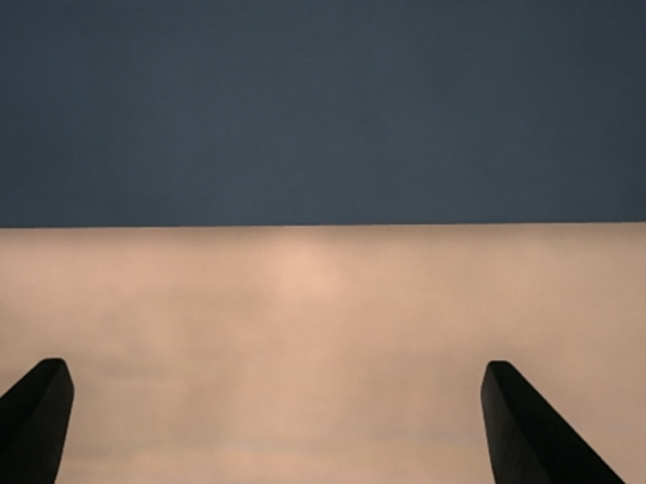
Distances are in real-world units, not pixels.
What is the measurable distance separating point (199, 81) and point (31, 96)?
0.038 meters

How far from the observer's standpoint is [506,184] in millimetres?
144

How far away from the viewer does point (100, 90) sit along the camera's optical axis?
0.135 meters

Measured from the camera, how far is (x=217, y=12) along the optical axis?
0.130m

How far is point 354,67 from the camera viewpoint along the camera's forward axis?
0.441 ft

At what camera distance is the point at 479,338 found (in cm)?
16.3

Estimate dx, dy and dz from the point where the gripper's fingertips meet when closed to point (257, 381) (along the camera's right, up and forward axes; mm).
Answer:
(-9, -10, 46)

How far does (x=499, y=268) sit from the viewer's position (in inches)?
6.17

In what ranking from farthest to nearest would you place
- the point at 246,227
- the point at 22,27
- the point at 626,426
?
the point at 626,426 > the point at 246,227 > the point at 22,27

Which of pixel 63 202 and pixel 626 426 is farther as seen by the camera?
pixel 626 426

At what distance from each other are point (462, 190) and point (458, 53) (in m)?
0.031

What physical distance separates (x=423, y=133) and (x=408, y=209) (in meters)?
0.018

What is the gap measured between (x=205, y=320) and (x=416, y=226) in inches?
2.37

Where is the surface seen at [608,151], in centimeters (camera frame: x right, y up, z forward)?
(6.6, 2.1, 14.2)

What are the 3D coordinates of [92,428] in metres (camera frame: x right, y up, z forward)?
(-0.065, -0.053, 0.171)

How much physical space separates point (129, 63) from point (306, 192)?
0.049 metres

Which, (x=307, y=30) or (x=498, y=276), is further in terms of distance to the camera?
(x=498, y=276)

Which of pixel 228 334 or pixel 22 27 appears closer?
pixel 22 27

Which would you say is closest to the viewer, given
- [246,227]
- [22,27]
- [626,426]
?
[22,27]

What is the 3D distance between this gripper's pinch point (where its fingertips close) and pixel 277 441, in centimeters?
6.0

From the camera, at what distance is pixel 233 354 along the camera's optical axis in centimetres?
16.4

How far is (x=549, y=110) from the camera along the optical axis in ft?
0.454

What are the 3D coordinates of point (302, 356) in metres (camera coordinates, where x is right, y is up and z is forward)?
(-0.006, -0.031, 0.164)

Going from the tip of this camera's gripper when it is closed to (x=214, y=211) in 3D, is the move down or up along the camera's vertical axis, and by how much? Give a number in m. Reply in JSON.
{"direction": "up", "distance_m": 0.035}

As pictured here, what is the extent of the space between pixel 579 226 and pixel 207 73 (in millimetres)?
97

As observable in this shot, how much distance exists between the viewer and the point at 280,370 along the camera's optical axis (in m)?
0.166

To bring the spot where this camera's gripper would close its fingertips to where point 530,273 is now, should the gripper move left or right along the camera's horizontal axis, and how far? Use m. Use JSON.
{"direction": "right", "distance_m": 0.062}
